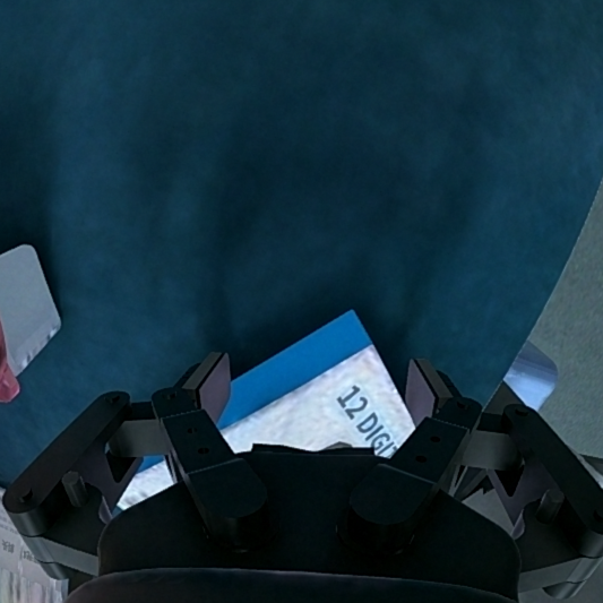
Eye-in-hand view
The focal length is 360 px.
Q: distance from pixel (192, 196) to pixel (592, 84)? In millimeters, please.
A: 207 mm.
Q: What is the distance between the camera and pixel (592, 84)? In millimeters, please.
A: 119 mm.
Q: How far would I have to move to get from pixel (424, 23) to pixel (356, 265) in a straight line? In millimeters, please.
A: 111 mm.
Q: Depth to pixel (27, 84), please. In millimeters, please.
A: 105 mm.
